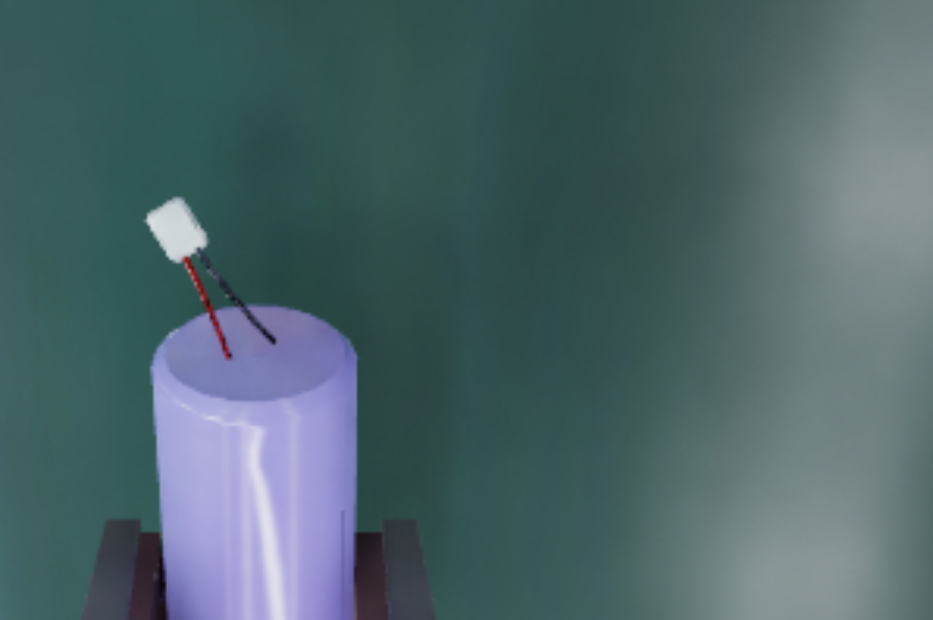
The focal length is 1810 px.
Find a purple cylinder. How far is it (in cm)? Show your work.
Pixel: (289, 521)
Opposite edges: (162, 551), (353, 547)
Size in the image = √((353 − 162)² + (551 − 547)²) = 191 px
Actual size ≈ 1.8 cm
Distance from the camera = focal length × actual size / size in the image = 1810 × 1.8 / 191 = 17.1 cm
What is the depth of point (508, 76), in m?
0.187
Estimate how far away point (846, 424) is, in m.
0.220
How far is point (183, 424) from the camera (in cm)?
15.6
